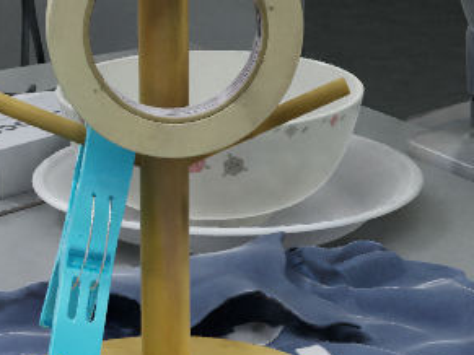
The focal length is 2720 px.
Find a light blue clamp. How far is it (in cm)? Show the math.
Pixel: (103, 222)
Opposite edges: (58, 245), (115, 255)
Size in pixels = √((115 - 58)² + (255 - 245)²) = 58 px
Physical size ≈ 2.8 cm
Distance from the camera = focal length × physical size / size in pixels = 2720 × 2.8 / 58 = 131.3 cm
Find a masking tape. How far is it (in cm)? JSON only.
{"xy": [280, 31], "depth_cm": 119.7}
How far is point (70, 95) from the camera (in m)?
1.199
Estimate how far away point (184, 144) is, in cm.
120.7
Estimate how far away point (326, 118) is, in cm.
152.0
